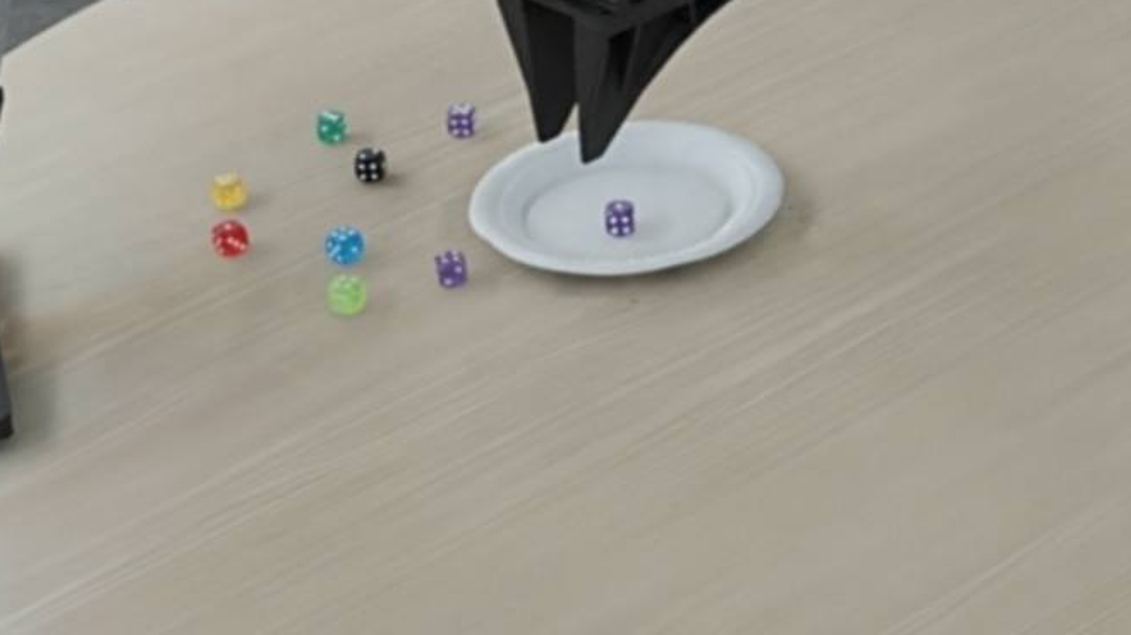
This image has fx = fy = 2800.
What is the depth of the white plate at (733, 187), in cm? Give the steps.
True span ≈ 15.7 cm
Edges: (471, 198), (780, 198)
Apparent span = 780 - 471 = 309 px
Depth = focal length · true span / apparent span = 2800 · 15.7 / 309 = 142.3 cm
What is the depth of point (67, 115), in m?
1.565
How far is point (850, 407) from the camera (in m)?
1.247
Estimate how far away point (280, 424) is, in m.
1.268
